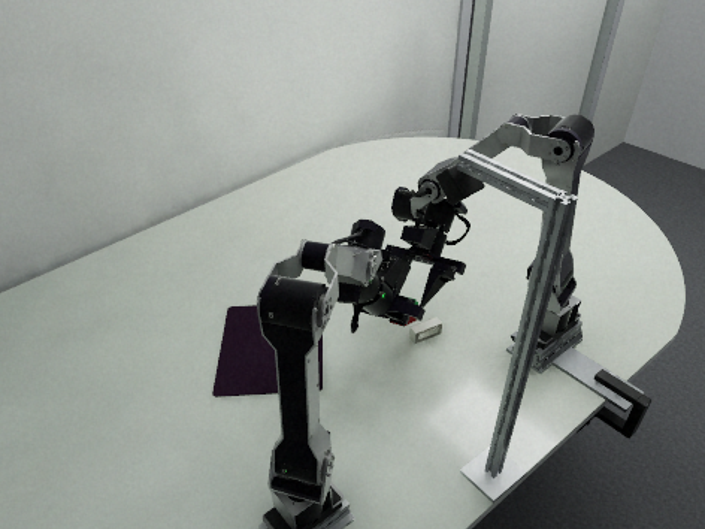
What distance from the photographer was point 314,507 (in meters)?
0.79

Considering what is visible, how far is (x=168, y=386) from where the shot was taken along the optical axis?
3.566ft

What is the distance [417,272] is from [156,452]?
0.69 m

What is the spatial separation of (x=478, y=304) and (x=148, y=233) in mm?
856

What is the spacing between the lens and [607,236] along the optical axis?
56.45 inches

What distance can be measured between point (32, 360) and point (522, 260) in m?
1.10

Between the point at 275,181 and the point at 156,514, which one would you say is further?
the point at 275,181

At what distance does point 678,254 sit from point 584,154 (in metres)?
1.95

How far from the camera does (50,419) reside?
1028mm

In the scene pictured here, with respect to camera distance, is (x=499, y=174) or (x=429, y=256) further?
(x=429, y=256)

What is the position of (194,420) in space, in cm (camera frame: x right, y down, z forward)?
(-28.8, 28.5, 102.4)

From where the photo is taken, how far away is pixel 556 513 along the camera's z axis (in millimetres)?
1655

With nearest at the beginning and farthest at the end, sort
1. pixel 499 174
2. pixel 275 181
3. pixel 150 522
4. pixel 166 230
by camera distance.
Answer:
pixel 499 174 → pixel 150 522 → pixel 166 230 → pixel 275 181

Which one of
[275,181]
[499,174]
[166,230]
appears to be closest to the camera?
[499,174]

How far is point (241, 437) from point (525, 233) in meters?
0.85

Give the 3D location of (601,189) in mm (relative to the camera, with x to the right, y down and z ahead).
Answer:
(660, -199, 1601)

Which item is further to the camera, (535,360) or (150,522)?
(535,360)

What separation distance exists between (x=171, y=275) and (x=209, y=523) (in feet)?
2.12

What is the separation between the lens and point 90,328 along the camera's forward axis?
47.87 inches

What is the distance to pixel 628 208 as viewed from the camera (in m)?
1.53

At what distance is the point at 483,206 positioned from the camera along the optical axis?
1548 millimetres

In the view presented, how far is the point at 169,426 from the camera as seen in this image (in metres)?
1.01

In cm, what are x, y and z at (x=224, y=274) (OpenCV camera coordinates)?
(-30.4, 2.3, 135.2)
